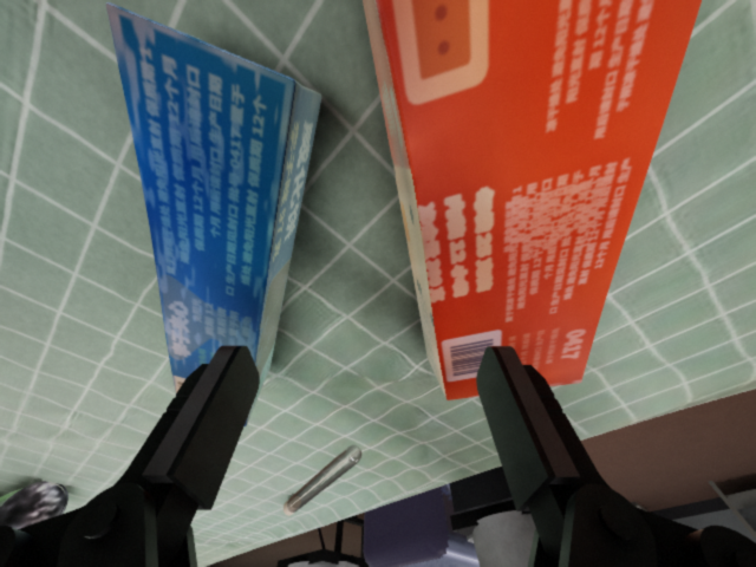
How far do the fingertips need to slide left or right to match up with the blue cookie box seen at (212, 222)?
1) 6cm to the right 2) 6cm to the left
2
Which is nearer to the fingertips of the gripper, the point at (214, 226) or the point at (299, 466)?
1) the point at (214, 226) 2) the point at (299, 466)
1
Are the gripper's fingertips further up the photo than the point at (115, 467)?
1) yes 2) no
1
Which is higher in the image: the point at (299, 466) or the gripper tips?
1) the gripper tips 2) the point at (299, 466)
1
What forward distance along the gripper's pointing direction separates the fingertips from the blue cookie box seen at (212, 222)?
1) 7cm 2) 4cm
2
